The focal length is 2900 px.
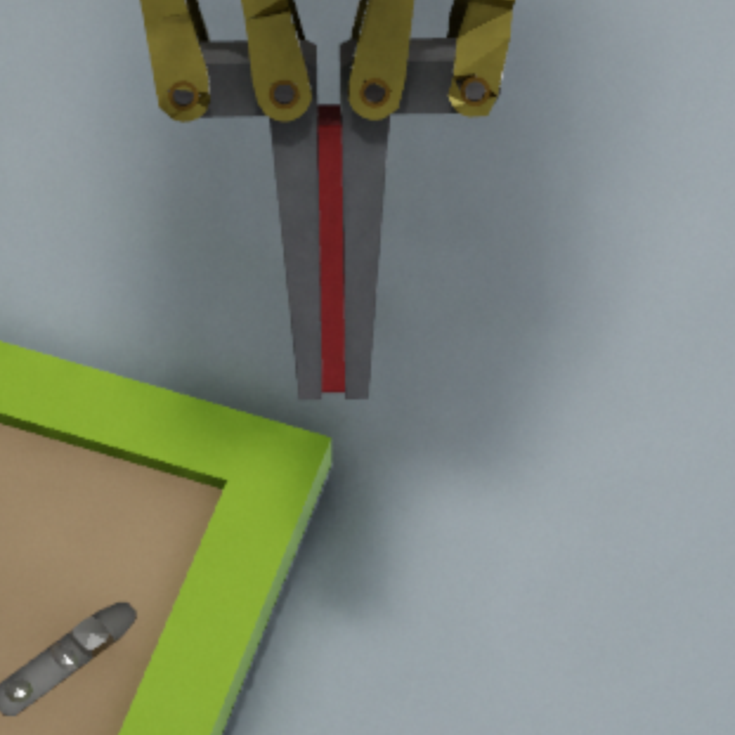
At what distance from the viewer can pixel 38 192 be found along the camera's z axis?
723mm

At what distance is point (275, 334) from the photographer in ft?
2.296

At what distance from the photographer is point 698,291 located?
27.90 inches

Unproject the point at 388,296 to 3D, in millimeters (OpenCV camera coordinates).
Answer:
(5, -17, 707)

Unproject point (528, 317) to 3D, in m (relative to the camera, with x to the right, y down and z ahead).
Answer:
(0.039, -0.012, 0.704)

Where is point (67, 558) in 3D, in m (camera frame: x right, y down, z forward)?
(-0.067, 0.043, 0.649)

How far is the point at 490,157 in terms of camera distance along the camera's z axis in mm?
731

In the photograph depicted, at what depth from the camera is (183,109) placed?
568 mm

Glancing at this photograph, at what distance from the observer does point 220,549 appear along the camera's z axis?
25.52 inches

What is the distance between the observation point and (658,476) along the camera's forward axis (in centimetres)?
67.9

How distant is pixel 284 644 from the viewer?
0.653 metres

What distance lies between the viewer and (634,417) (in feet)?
2.257
